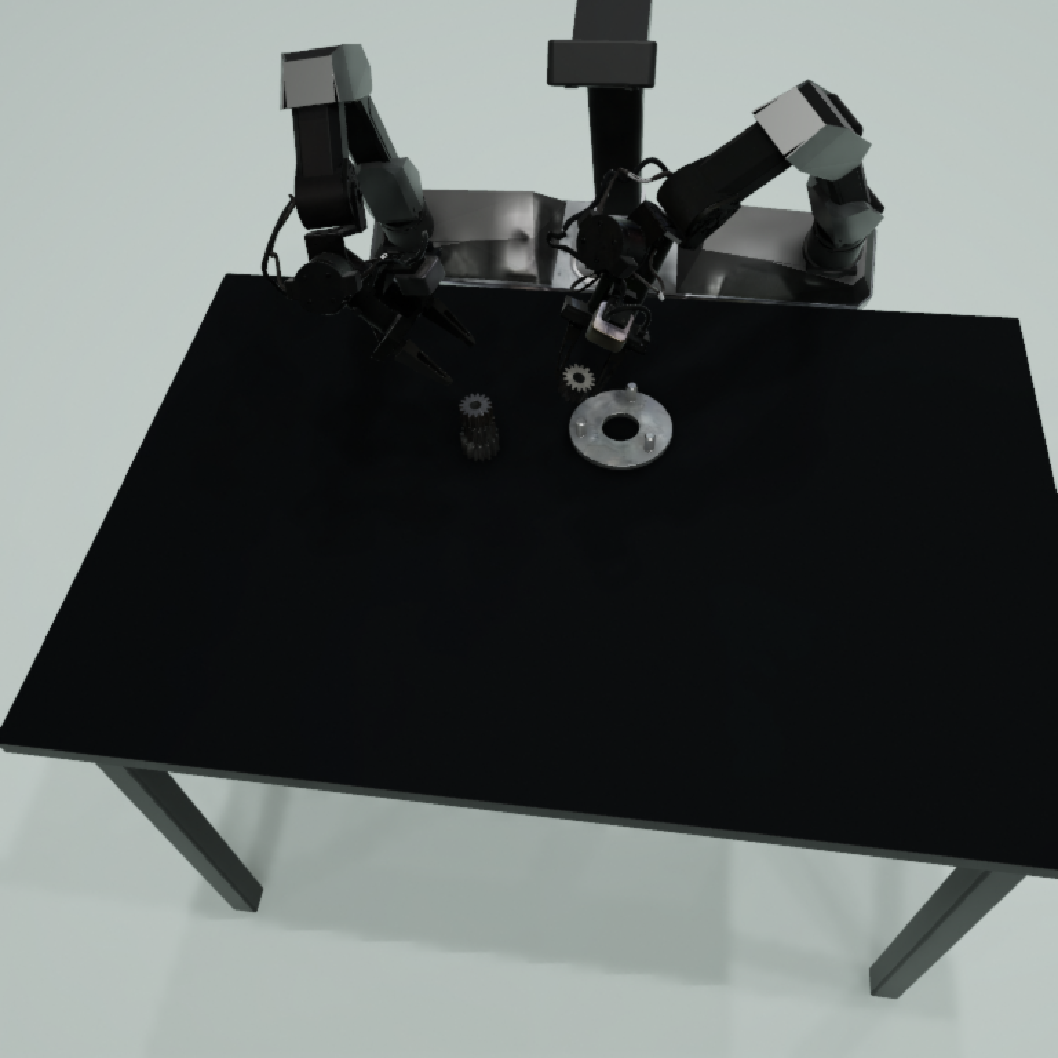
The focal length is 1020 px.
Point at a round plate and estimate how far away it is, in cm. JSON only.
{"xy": [624, 455], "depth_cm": 132.1}
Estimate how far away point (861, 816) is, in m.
1.029
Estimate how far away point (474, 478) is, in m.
1.321
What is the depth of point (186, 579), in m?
1.248
